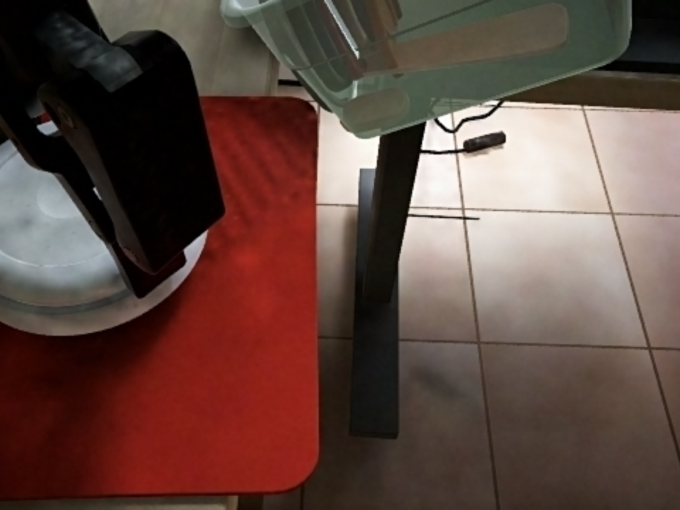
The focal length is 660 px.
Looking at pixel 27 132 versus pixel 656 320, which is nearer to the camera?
pixel 27 132

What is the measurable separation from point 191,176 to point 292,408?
0.339 ft

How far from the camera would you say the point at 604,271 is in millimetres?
1365

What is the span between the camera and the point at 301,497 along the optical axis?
108.6 centimetres

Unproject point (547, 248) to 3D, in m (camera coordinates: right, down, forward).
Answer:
(0.430, -0.013, 1.392)

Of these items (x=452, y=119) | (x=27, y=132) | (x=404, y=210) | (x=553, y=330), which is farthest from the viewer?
(x=452, y=119)

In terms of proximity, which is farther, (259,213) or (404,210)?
(404,210)

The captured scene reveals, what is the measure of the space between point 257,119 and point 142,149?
17.3 cm

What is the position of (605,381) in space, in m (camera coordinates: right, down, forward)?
(0.484, 0.232, 1.227)

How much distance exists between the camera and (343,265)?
1.348m

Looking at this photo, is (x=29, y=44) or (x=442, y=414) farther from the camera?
(x=442, y=414)

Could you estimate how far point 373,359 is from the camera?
3.693ft

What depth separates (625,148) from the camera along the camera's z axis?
1563 millimetres

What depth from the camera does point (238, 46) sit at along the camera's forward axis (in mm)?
344

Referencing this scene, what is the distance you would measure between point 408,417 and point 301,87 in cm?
87.3

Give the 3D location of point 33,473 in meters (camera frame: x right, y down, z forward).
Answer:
(-0.101, 0.072, 0.214)

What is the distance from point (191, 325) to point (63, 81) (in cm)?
13.0

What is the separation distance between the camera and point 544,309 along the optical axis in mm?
1308

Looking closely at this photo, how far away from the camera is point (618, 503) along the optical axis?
110.5 centimetres

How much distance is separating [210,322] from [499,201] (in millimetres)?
1281

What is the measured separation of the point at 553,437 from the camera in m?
1.164

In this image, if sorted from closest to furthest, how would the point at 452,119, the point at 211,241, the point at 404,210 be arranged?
the point at 211,241
the point at 404,210
the point at 452,119

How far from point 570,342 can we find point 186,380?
45.36 inches
